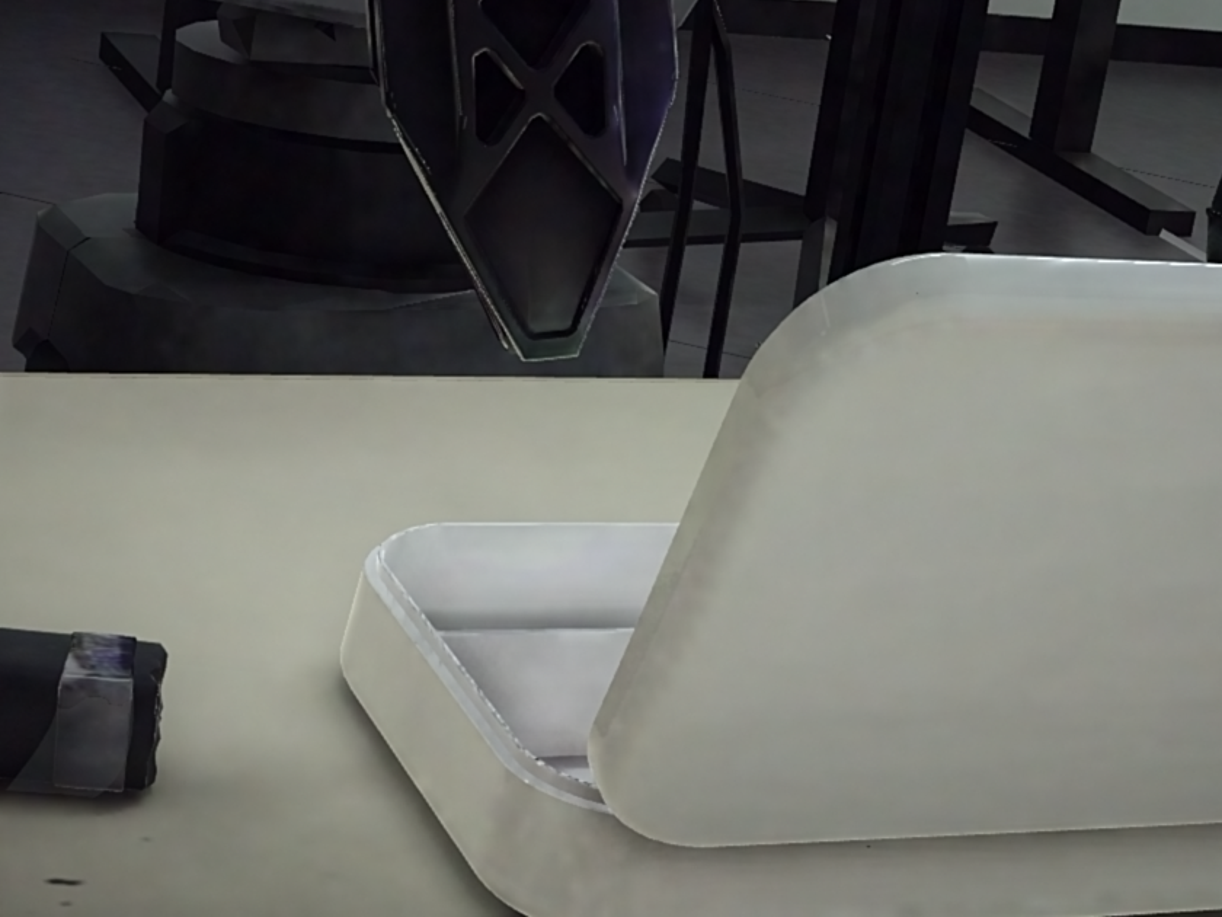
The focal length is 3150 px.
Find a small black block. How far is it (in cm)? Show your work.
Position in the image: (76, 681)
Endpoints: (76, 795), (84, 631)
Apparent size = √((84 - 76)² + (795 - 631)²) = 164 px
True size ≈ 2.1 cm
Depth = focal length · true size / apparent size = 3150 · 2.1 / 164 = 40.3 cm
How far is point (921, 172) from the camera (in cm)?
152.3
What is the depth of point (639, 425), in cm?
55.8
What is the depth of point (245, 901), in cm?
37.1
